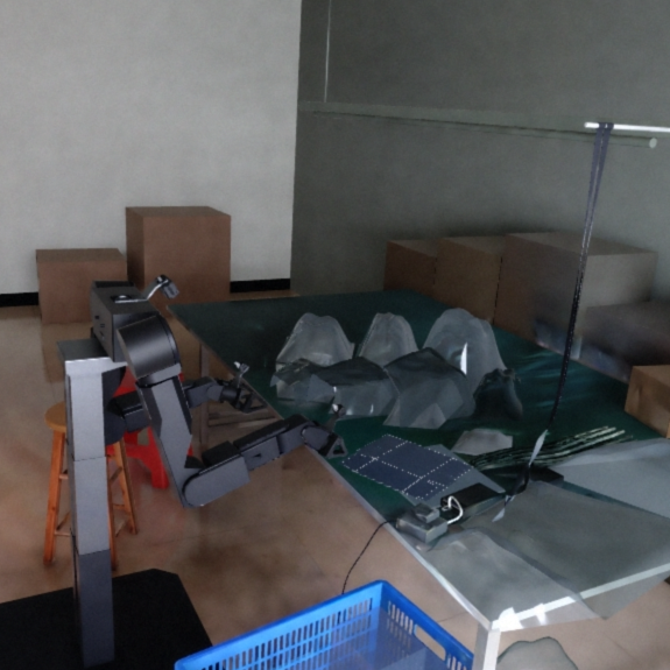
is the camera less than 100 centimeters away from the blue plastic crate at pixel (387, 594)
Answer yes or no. No.
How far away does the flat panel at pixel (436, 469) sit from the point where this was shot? Approx. 208 centimeters.
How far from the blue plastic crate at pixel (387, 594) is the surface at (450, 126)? Approx. 159 centimeters.
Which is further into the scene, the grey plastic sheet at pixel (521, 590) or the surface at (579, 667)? The surface at (579, 667).
